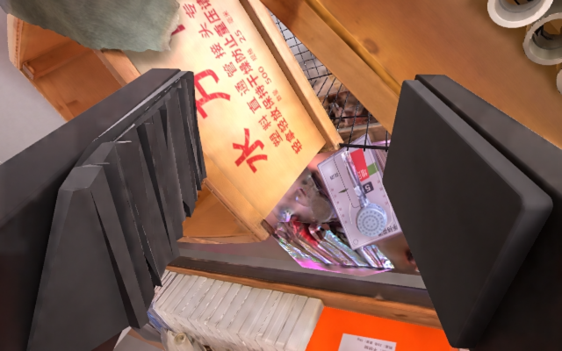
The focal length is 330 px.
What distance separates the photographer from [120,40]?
0.35m

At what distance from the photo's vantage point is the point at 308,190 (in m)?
0.97

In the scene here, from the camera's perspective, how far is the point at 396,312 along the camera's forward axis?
1.240ft

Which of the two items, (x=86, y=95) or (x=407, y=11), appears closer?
(x=407, y=11)

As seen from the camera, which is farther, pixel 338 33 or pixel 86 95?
pixel 86 95

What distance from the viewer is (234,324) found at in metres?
0.46

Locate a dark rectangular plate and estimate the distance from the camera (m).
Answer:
[382, 147], 0.529 m

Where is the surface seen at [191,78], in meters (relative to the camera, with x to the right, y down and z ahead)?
(-0.020, -0.022, 0.074)

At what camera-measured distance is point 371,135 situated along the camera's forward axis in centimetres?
77.6

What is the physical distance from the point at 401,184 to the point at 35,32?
56.9 centimetres

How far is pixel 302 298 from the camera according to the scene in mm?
450

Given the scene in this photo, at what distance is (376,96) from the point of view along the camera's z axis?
5.56 inches

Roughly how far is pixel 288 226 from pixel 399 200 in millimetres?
1038

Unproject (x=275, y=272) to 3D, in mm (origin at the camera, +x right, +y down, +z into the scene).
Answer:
(-9, 150, 511)

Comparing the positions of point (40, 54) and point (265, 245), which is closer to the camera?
point (40, 54)

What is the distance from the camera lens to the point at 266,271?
1.709 feet

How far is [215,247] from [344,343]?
3.919 ft

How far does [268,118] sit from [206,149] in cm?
12.1
